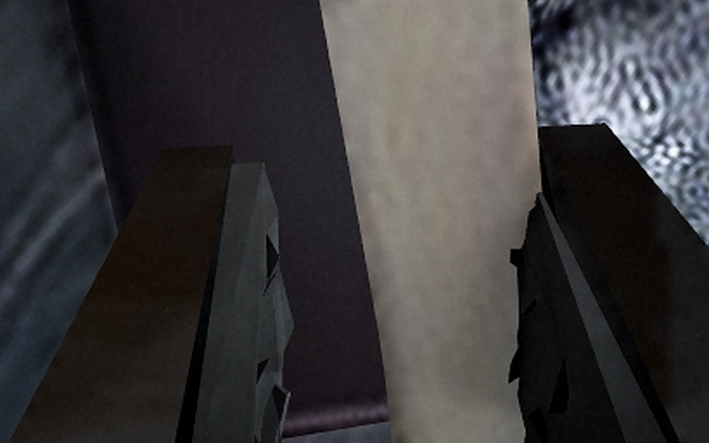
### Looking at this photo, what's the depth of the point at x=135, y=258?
2 inches.

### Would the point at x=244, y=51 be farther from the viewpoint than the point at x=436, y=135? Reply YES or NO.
YES.

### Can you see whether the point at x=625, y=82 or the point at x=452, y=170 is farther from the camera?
The point at x=625, y=82.

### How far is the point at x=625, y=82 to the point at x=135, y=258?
4 inches.

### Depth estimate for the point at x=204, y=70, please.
6 inches.

